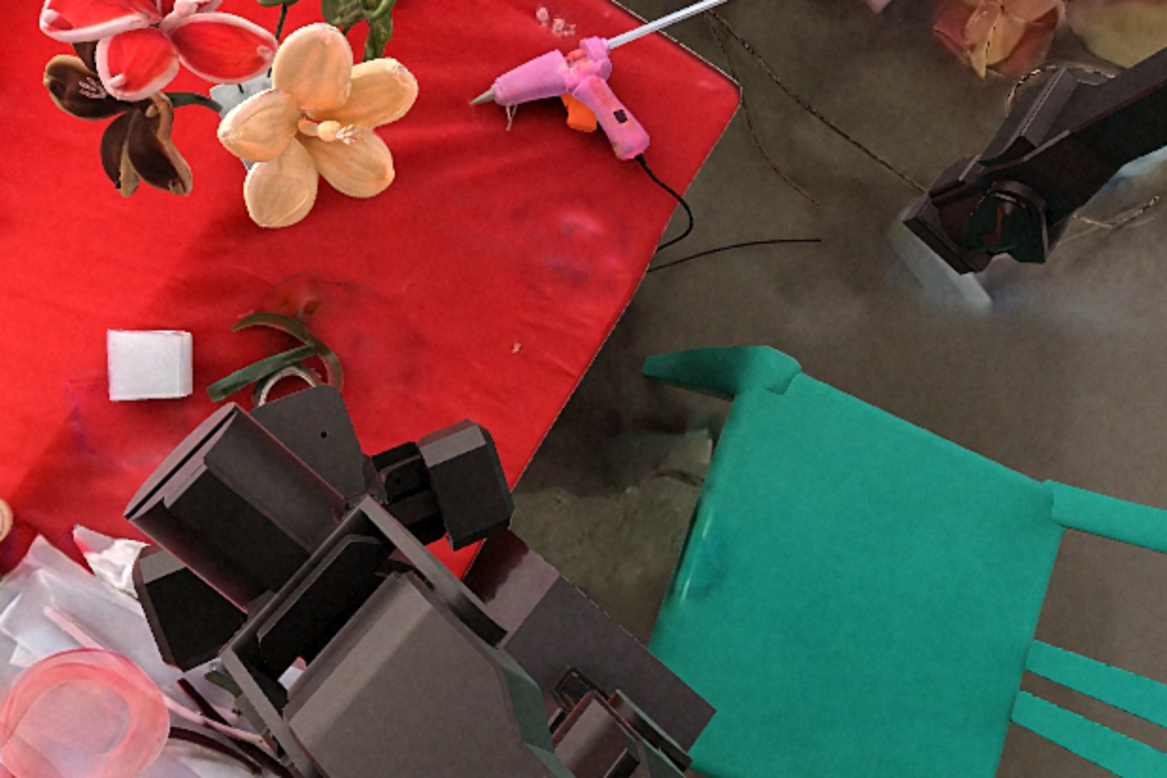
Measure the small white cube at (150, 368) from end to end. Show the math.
Actual size ≈ 4.8 cm
Opposite edges: (150, 330), (150, 398)
Size in pixels = 398 - 330 = 68 px
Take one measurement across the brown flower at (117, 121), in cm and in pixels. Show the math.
Actual size ≈ 10.3 cm
Opposite edges: (43, 83), (180, 154)
Size in pixels = √((180 - 43)² + (154 - 83)²) = 154 px
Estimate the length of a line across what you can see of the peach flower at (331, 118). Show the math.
Actual size ≈ 12.0 cm
Opposite edges: (253, 220), (378, 58)
Size in pixels = √((378 - 253)² + (220 - 58)²) = 205 px
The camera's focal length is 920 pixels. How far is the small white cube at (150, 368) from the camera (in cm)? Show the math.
Distance from the camera = focal length · actual size / size in pixels = 920 · 4.8 / 68 = 64.9 cm
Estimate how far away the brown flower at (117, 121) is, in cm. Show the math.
Distance from the camera = focal length · actual size / size in pixels = 920 · 10.3 / 154 = 61.5 cm
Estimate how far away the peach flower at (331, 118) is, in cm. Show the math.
Distance from the camera = focal length · actual size / size in pixels = 920 · 12.0 / 205 = 53.9 cm
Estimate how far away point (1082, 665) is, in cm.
84.3
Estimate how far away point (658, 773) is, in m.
0.438
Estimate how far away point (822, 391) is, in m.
0.880
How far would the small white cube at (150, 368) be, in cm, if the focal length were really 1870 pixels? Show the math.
Distance from the camera = focal length · actual size / size in pixels = 1870 · 4.8 / 68 = 132.0 cm
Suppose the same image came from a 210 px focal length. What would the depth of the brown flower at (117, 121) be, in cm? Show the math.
Distance from the camera = focal length · actual size / size in pixels = 210 · 10.3 / 154 = 14.0 cm
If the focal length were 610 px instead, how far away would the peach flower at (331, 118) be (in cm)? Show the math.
Distance from the camera = focal length · actual size / size in pixels = 610 · 12.0 / 205 = 35.7 cm
